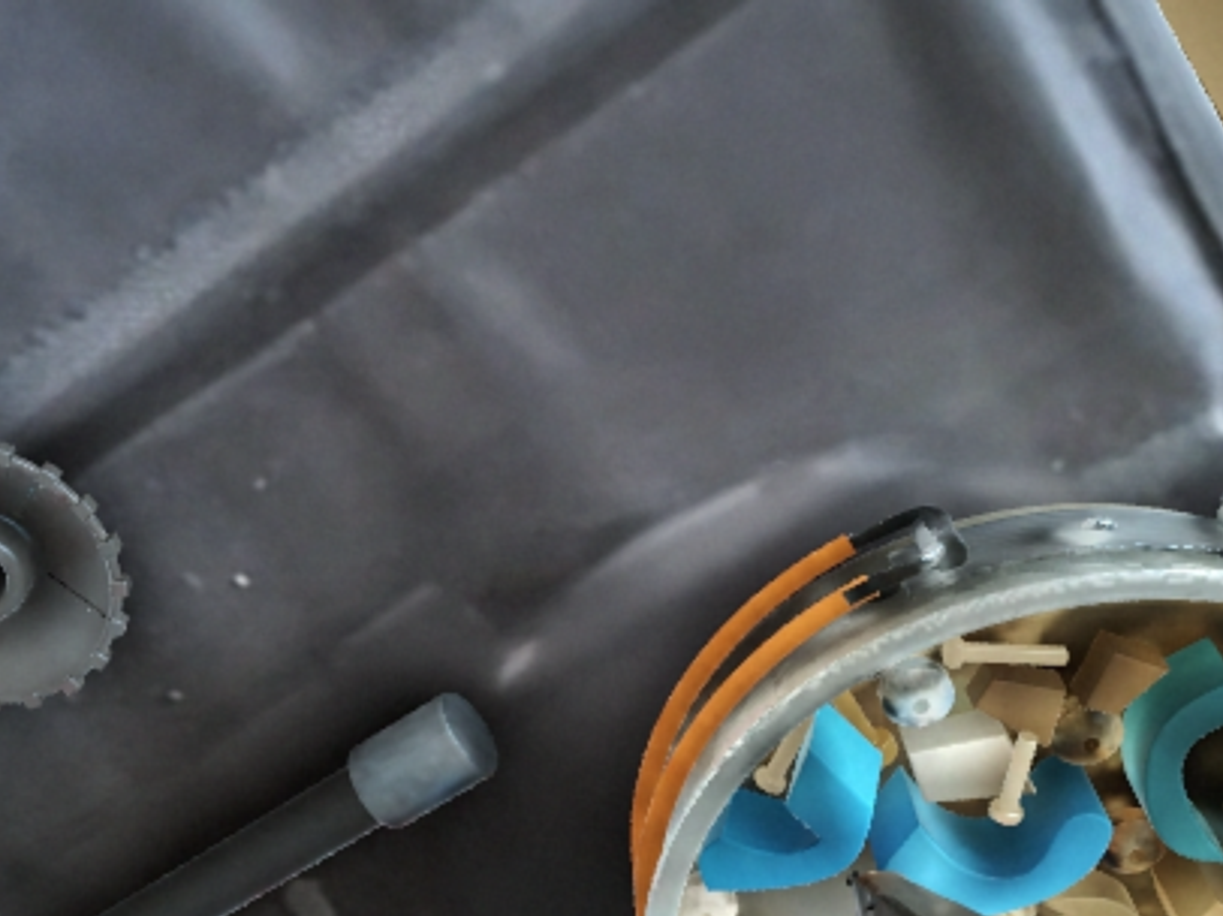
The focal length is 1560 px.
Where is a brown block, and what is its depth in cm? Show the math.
Pixel: (1022, 691)
Edge pixels: (977, 669), (1059, 714)
Size in pixels = sqrt((1059 - 977)**2 + (714 - 669)**2) = 94 px
Actual size ~ 1.7 cm
Distance from the camera = focal length * actual size / size in pixels = 1560 * 1.7 / 94 = 28.2 cm
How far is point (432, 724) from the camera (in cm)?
28.3
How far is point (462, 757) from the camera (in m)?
0.282
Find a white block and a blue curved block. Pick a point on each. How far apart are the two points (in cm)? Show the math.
White block: pixel (977, 742), depth ~ 28.3 cm
Blue curved block: pixel (781, 833), depth ~ 28.9 cm
Difference in the image plane ~ 3.9 cm
Depth difference = 28.9 - 28.3 = 0.6 cm
Straight-line distance = sqrt(difference in the image plane**2 + depth difference**2) = sqrt(3.9**2 + 0.6**2) = 3.9 cm
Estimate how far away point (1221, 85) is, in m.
0.667
